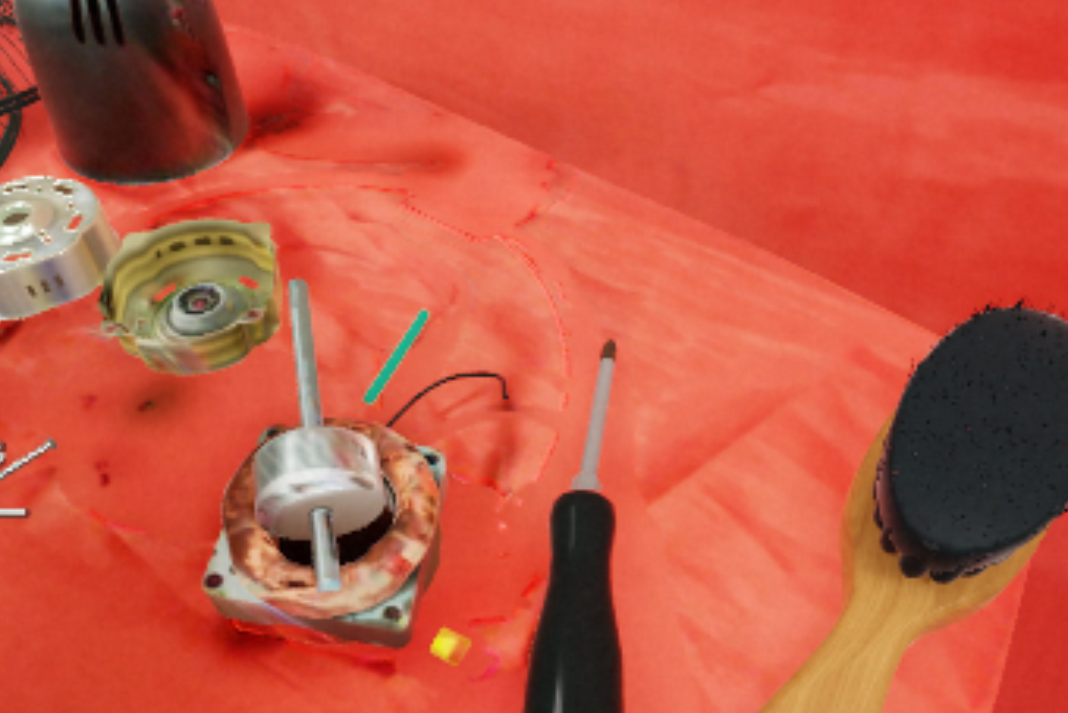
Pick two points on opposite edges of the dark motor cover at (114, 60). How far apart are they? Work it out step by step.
Physical size ≈ 10.1 cm
Edge pixels: (38, 85), (222, 25)
Apparent size = sqrt((222 - 38)^2 + (85 - 25)^2) = 194 px
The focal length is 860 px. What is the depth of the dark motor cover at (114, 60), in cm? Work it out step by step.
Depth = focal length * physical size / apparent size = 860 * 10.1 / 194 = 44.8 cm
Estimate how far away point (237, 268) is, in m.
0.439
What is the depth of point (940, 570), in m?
0.287
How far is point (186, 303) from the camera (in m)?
0.409
